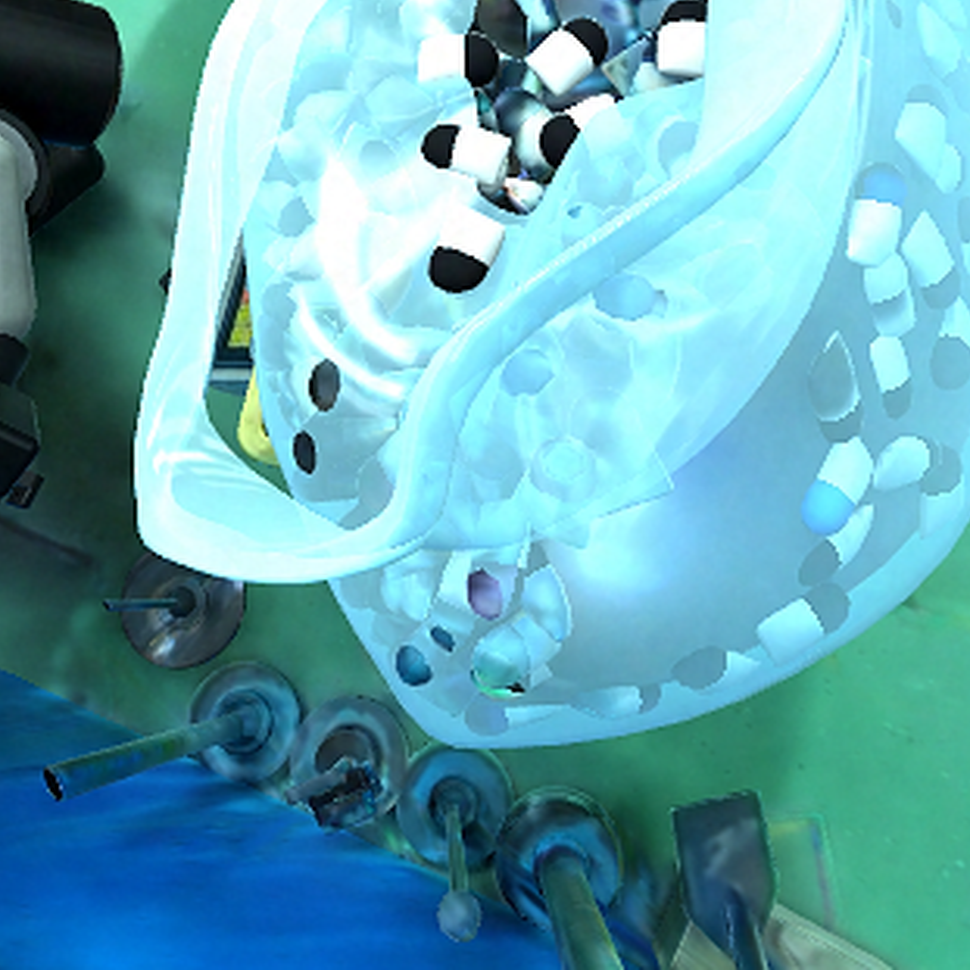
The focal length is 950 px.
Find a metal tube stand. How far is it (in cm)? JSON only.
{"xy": [569, 862], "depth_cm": 76.9}
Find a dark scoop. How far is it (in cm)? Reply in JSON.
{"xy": [722, 846], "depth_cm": 76.3}
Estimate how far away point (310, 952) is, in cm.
60.3
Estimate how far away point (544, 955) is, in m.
0.76
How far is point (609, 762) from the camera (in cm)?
87.2
